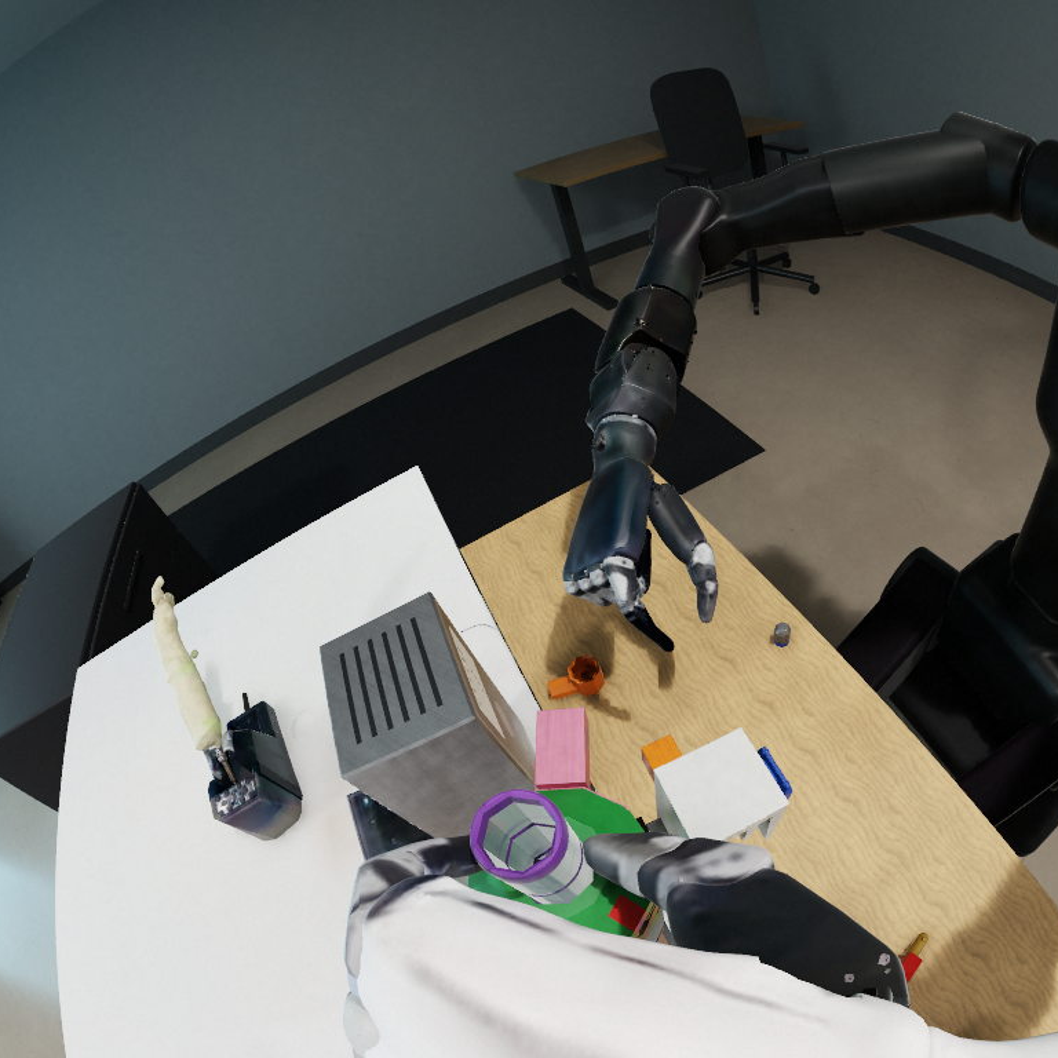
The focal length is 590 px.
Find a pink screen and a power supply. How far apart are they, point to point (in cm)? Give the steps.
Pink screen: pixel (558, 763), depth: about 19.5 cm
Power supply: pixel (409, 699), depth: about 36.0 cm
Gap in the image plane: about 9.5 cm
Depth gap = 36.0 - 19.5 = 16.5 cm
Distance = sqrt(gap in the image plane^2 + depth gap^2) = sqrt(9.5^2 + 16.5^2) = 19.0 cm
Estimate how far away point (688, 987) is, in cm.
5.9
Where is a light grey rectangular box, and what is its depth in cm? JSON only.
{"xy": [755, 788], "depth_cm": 16.4}
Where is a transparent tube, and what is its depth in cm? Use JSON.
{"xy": [557, 878], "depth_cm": 13.0}
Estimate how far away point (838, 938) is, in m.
0.077
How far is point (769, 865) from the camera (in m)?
0.113
